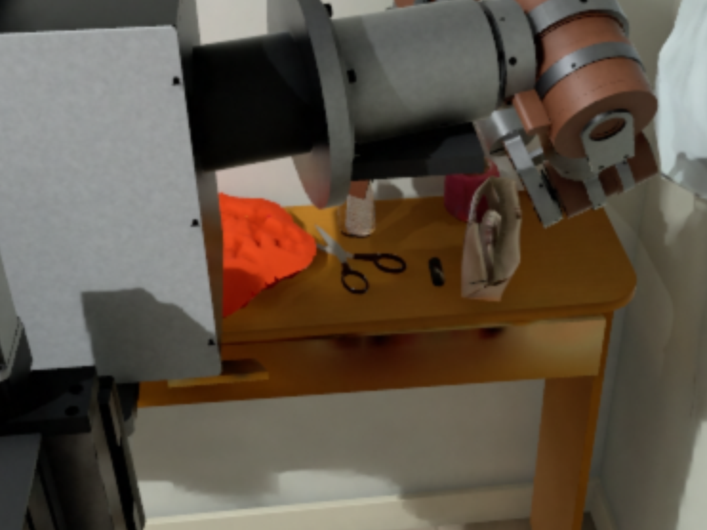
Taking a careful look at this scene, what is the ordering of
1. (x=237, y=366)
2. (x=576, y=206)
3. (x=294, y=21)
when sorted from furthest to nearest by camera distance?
(x=237, y=366) > (x=576, y=206) > (x=294, y=21)

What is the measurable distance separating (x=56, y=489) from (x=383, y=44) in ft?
1.229

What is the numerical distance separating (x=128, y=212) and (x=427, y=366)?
82.1 centimetres

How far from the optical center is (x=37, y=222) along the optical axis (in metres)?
0.708

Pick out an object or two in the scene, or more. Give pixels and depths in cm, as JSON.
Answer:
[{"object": "wooden furniture", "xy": [536, 344], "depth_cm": 146.1}, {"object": "white thread spool", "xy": [364, 210], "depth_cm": 146.8}, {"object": "beige pouch", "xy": [511, 214], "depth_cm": 145.9}, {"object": "scissors", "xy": [334, 244], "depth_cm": 155.7}]

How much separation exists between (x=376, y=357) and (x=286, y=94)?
0.758 meters

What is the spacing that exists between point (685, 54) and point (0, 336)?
37.54 inches

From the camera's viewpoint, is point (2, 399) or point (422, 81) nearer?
point (2, 399)

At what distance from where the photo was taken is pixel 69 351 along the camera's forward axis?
773mm

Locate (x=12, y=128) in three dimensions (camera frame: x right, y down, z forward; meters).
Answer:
(-0.211, -0.084, 0.668)

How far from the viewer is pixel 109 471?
28.09 inches

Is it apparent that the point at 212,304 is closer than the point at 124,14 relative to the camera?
No

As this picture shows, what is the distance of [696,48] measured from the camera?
126.5 centimetres

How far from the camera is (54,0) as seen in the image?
0.676 m

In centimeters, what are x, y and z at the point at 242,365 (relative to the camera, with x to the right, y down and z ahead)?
(-14.8, 13.4, 142.8)

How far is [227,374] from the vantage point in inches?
55.66

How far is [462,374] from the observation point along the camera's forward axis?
148.3 cm

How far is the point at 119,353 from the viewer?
0.778 metres
